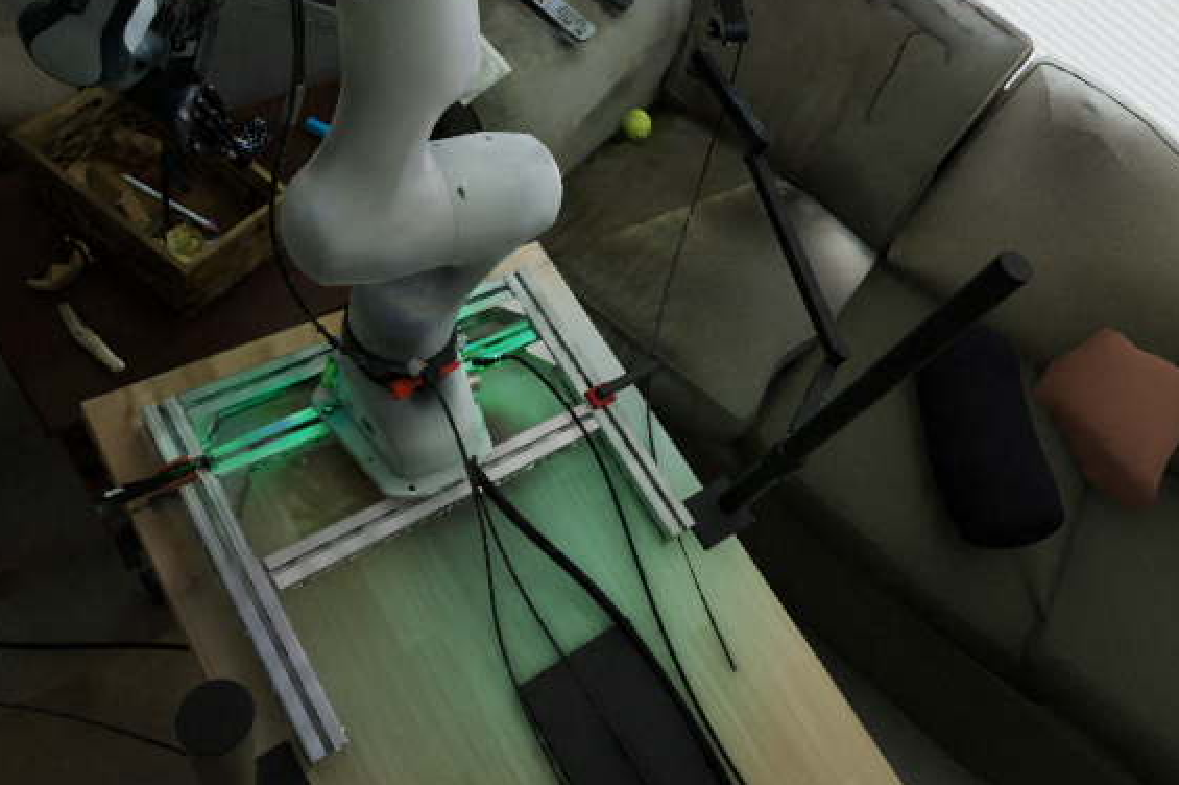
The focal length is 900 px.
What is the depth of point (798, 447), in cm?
101.0
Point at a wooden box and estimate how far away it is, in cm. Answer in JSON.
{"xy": [211, 193], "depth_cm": 133.2}
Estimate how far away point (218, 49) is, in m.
1.527
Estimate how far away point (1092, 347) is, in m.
1.785
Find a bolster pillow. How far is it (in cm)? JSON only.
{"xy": [963, 420], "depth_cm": 160.6}
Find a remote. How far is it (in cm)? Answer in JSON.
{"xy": [539, 3], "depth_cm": 156.4}
